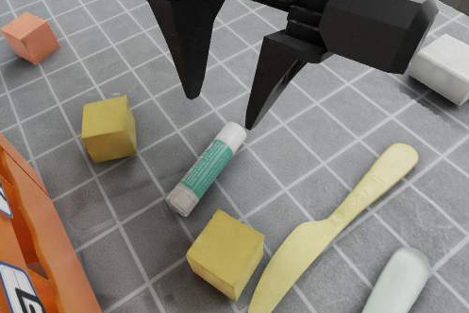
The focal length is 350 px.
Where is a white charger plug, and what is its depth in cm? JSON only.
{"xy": [466, 77], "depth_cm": 27.9}
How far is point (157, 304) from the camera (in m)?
0.22
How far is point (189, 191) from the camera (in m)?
0.25
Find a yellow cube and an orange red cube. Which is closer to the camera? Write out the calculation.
Yellow cube: pixel (226, 251), depth ≈ 20.4 cm
Orange red cube: pixel (33, 34), depth ≈ 35.5 cm
Compare the depths: 20.4 < 35.5
Closer: yellow cube
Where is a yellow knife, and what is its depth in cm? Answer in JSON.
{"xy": [366, 193], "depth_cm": 24.8}
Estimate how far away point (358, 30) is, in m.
0.14
